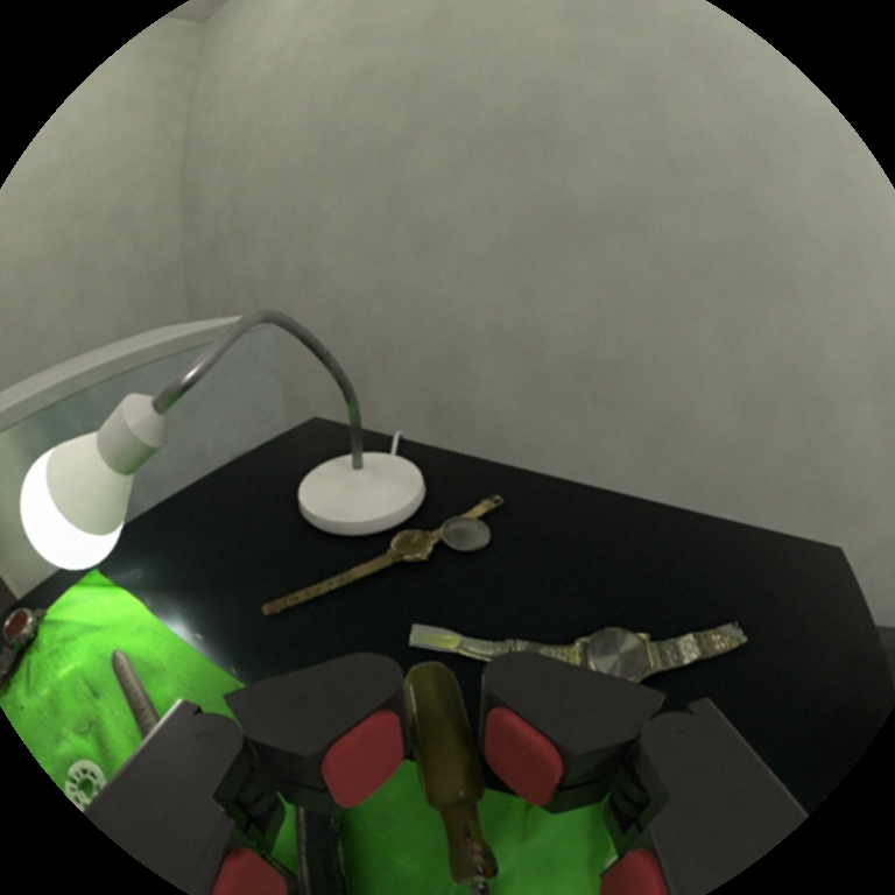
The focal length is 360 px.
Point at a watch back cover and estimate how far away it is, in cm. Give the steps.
Location: (460, 531)
Endpoints: (440, 533), (489, 533)
Size in the image = 489 - 440 = 49 px
Physical size ≈ 3.9 cm
Depth = focal length · physical size / size in the image = 360 · 3.9 / 49 = 28.7 cm
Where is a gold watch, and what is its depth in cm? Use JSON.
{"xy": [406, 550], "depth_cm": 25.4}
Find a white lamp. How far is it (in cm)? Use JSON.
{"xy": [89, 484], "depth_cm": 13.1}
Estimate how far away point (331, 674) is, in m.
0.092
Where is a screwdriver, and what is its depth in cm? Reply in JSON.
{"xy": [452, 749], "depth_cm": 8.9}
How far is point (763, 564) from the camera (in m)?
0.213
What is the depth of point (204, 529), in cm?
27.0
